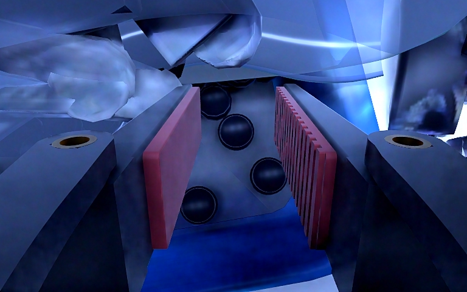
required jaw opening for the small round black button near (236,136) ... 16 mm
